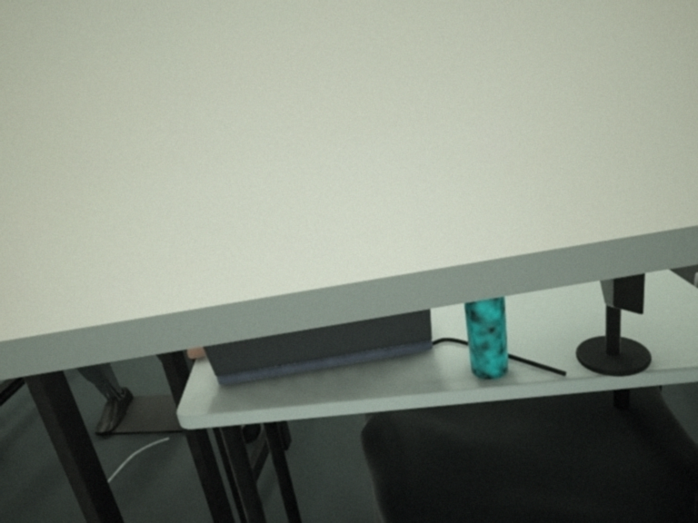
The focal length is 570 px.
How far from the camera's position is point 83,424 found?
0.773 metres

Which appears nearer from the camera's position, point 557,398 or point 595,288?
point 595,288

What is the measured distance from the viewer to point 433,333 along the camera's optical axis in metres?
0.781

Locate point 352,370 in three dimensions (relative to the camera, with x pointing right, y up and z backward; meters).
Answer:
(0.004, -0.138, -0.730)

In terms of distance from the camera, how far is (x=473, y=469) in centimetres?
90.7

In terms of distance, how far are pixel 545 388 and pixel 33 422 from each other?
5.966 ft

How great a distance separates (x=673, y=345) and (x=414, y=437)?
1.497ft

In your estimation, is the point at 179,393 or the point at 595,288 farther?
the point at 179,393

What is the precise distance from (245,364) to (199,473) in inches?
19.75

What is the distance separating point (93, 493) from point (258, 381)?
286 mm

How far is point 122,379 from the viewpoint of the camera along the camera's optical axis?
206.1cm

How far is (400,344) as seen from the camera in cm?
73.2

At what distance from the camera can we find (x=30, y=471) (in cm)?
165.6

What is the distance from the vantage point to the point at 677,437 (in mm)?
904

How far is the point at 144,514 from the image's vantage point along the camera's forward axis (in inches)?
56.17

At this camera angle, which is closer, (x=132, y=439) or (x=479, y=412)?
(x=479, y=412)

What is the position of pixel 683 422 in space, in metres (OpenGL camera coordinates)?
(0.834, -0.402, -1.427)
